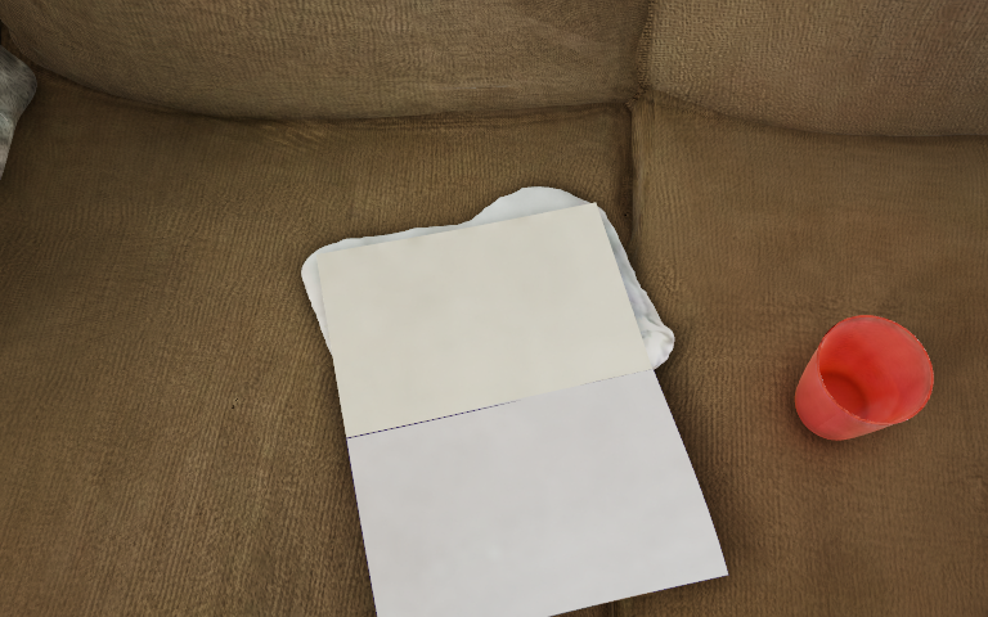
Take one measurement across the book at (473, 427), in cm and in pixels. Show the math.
Physical size ≈ 22.6 cm
Opposite edges: (348, 451), (662, 392)
Size in pixels = √((662 − 348)² + (451 − 392)²) = 319 px
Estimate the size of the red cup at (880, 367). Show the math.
Physical size ≈ 9.3 cm
Opposite edges: (795, 396), (927, 352)
Size in pixels = √((927 − 795)² + (396 − 352)²) = 139 px
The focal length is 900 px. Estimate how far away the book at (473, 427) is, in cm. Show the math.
Depth = focal length × physical size ÷ size in pixels = 900 × 22.6 ÷ 319 = 63.8 cm
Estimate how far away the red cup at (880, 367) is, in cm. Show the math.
Depth = focal length × physical size ÷ size in pixels = 900 × 9.3 ÷ 139 = 60.2 cm
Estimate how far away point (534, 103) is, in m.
0.77
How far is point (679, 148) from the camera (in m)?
0.75
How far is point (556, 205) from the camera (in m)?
0.74
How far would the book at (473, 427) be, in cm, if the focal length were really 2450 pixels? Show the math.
Depth = focal length × physical size ÷ size in pixels = 2450 × 22.6 ÷ 319 = 173.6 cm
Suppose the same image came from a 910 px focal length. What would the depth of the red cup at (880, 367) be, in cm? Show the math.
Depth = focal length × physical size ÷ size in pixels = 910 × 9.3 ÷ 139 = 60.9 cm
